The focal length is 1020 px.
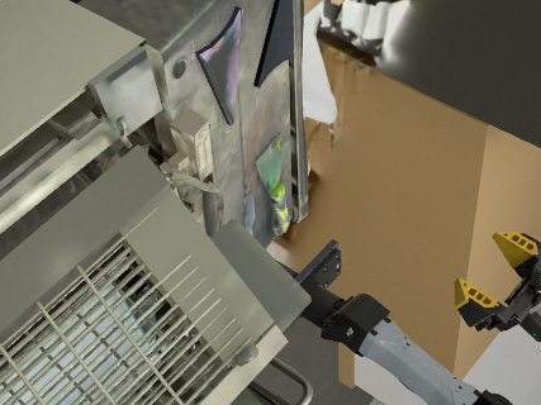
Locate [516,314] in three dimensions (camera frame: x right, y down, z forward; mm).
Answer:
(330, 151, 1379)

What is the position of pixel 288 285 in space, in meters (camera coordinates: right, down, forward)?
(0.021, 0.098, 1.215)

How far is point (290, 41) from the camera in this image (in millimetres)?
1334

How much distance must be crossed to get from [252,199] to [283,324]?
1.016 ft

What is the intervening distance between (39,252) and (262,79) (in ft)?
1.425

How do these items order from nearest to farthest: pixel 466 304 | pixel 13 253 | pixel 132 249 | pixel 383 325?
pixel 13 253, pixel 132 249, pixel 466 304, pixel 383 325

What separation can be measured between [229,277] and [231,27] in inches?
11.67

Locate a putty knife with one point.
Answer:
[269,174]

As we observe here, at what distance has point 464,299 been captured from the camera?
54.69 inches

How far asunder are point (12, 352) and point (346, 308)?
0.782 metres

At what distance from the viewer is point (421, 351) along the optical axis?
5.404ft

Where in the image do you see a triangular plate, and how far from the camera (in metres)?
(224, 56), 1.207 metres

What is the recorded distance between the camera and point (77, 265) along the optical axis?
102.1cm

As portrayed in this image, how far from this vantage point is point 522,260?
57.18 inches

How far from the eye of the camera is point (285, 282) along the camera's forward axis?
121.5 centimetres

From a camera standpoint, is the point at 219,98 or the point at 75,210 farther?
the point at 219,98

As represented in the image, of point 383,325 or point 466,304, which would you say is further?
point 383,325

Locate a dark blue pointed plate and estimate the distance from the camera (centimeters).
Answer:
[284, 12], 128.4 centimeters

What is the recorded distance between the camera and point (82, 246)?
1.023 meters

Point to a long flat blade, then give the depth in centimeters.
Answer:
[248,199], 145.2 centimeters

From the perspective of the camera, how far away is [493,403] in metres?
1.605
